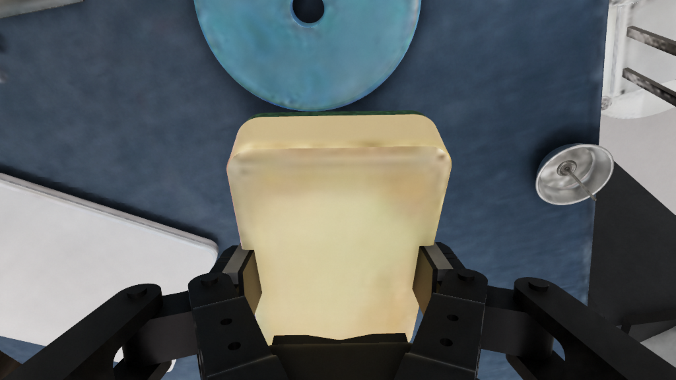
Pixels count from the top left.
[request] Quick one: depth of the spot at pixel (266, 305)?
1: 0.317 m
2: 0.461 m
3: 0.218 m
4: 0.150 m
[reply] 4
[request] Please tell me the depth of the spot at pixel (333, 340) as seen from the camera.
1: 0.085 m
2: 0.167 m
[reply] 1
[request] distance camera the small silver bowl near (554, 185)
1: 0.255 m
2: 0.128 m
[reply] 1
[request] Would the spot at pixel (280, 342) be farther from the viewpoint than the spot at pixel (34, 253)?
1: No
2: Yes
[reply] 1
